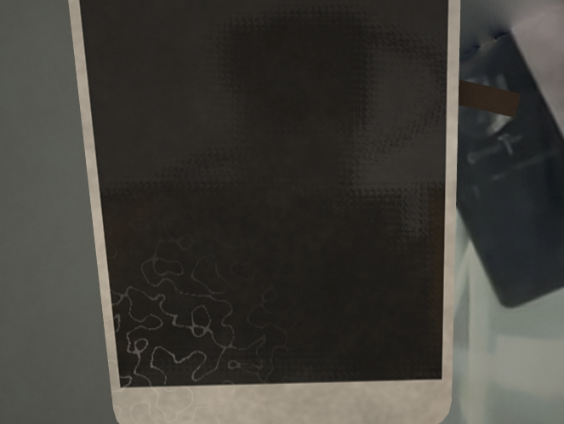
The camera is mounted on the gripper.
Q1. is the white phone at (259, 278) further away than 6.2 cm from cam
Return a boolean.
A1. True

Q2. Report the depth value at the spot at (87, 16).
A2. 11.1 cm

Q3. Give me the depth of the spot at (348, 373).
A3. 12.6 cm

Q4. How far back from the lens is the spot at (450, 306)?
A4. 12.2 cm

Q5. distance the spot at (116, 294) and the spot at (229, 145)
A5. 3.9 cm

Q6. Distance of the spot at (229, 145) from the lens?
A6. 11.6 cm

